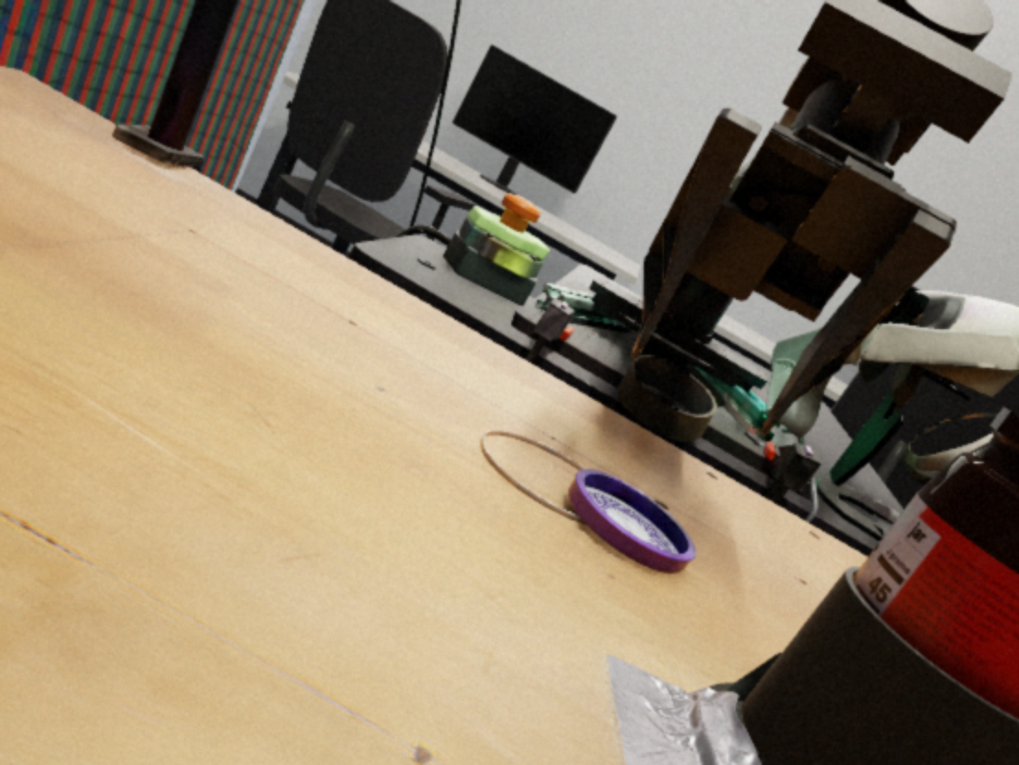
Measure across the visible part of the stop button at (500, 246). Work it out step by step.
Actual size ~ 9.6 cm
Endpoints: (481, 286), (524, 198)
Size in pixels = sqrt((524 - 481)**2 + (286 - 198)**2) = 98 px
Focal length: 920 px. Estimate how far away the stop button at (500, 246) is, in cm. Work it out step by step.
Depth = focal length * actual size / size in pixels = 920 * 9.6 / 98 = 90.1 cm
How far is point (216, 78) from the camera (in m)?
1.438
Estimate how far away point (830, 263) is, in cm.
47.7
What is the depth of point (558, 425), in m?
0.538
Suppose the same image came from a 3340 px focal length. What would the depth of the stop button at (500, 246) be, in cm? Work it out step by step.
Depth = focal length * actual size / size in pixels = 3340 * 9.6 / 98 = 327.2 cm
